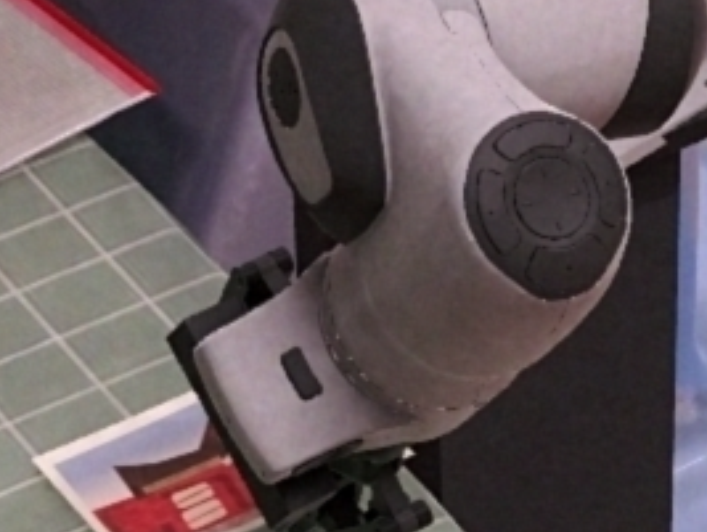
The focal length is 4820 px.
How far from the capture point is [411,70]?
1.847 meters

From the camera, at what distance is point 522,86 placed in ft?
6.062

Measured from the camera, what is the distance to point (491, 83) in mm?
1841

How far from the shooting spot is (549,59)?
6.179 ft

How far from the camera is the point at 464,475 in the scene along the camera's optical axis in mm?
2403

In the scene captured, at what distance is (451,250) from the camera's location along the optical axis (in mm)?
1820

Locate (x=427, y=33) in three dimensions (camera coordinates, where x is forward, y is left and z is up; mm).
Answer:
(1855, -29, 90)

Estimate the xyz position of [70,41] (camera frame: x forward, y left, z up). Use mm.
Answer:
(2397, 141, 112)

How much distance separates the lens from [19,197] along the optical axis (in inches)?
90.94

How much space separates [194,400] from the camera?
2.194 m

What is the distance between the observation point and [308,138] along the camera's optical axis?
6.145 feet

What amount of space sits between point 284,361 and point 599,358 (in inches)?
20.01

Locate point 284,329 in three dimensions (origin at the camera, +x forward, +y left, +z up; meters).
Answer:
(1.927, 0.028, -0.025)
